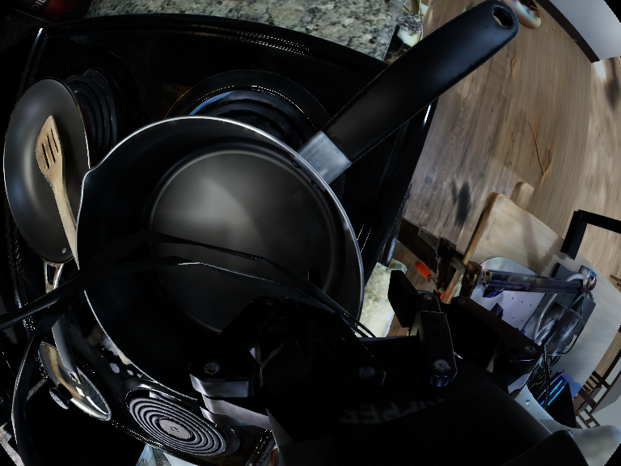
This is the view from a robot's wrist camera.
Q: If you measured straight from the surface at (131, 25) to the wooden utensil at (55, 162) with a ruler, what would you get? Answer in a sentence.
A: I'd say 176 mm.
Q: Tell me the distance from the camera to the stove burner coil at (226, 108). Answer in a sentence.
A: The camera is 201 mm from the stove burner coil at (226, 108).
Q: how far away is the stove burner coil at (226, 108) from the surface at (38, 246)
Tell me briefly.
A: Somewhere around 302 mm.
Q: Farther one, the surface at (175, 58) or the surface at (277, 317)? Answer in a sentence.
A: I'd go with the surface at (175, 58).
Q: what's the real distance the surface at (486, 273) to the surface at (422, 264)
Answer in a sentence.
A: My estimate is 191 mm.
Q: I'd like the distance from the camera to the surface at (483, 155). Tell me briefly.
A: 1078 mm from the camera.
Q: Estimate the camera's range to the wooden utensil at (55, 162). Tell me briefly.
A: Approximately 181 mm.
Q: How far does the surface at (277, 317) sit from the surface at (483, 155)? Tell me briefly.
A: Roughly 1388 mm.
